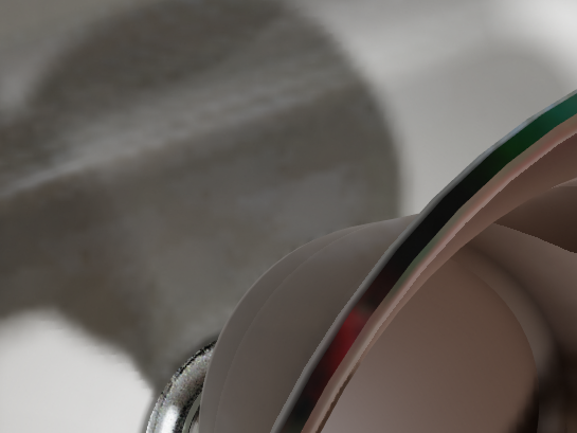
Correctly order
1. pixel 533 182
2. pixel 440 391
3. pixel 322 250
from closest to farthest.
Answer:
pixel 533 182
pixel 322 250
pixel 440 391

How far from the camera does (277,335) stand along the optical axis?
150mm

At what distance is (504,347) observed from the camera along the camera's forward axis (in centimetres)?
24.2

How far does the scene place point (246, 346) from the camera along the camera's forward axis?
17.4cm

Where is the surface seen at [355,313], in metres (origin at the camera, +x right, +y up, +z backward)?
(0.006, -0.009, -0.069)

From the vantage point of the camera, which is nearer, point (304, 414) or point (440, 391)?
point (304, 414)

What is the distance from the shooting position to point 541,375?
0.797ft

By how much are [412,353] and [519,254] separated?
0.044 metres

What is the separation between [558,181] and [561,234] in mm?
95

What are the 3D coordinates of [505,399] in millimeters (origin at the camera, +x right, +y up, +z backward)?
(67, -56, -240)

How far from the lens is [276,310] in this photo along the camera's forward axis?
0.166 metres

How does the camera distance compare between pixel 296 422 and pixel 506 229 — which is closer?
pixel 296 422

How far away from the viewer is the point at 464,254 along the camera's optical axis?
239mm

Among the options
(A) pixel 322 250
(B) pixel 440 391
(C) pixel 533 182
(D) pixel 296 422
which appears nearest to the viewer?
(D) pixel 296 422

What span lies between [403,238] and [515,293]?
0.593 feet

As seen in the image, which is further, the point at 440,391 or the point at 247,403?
the point at 440,391

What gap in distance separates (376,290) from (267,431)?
5.8 cm

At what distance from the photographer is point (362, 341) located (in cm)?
6.9

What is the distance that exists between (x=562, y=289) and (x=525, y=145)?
160 millimetres

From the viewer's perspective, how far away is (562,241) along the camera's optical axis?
19.4cm

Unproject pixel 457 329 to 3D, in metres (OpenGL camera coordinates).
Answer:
(0.052, -0.035, -0.239)

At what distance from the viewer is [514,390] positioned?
0.241 metres
